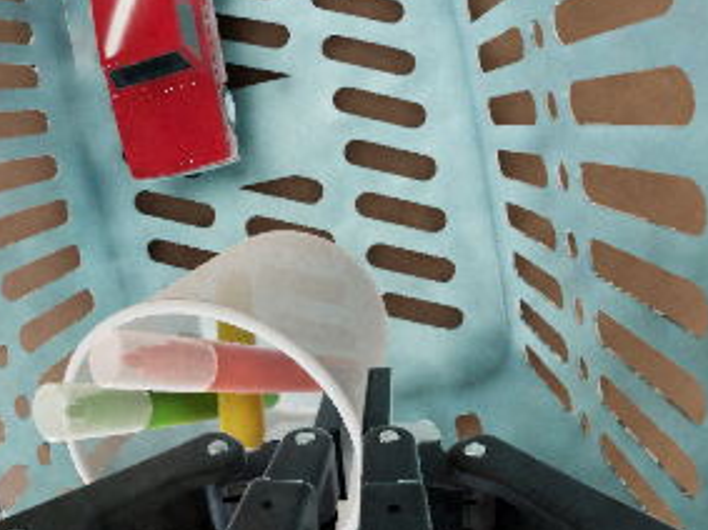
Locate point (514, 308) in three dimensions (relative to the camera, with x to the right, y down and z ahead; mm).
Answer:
(65, 18, 223)

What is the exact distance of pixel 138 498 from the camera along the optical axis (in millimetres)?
97

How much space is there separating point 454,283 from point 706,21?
6.94 inches

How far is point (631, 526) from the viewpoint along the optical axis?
0.081 m

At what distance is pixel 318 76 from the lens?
8.57 inches

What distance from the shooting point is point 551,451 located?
0.585ft

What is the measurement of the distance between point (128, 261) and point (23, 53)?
10.2 centimetres

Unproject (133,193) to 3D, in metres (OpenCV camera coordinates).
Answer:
(-0.096, -0.031, 0.232)

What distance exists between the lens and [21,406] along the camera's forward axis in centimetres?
26.8

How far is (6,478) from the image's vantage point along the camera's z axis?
28.3 centimetres

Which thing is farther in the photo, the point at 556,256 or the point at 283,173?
the point at 283,173

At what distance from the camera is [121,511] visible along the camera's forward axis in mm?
94

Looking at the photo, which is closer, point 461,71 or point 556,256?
point 556,256

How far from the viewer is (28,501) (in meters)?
0.157

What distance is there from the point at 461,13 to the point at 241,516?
18.5 cm

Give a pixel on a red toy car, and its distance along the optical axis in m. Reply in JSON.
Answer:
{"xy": [176, 88], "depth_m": 0.194}

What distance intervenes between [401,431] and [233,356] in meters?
0.057

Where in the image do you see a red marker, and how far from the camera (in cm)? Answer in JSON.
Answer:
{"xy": [201, 371], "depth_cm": 14.1}
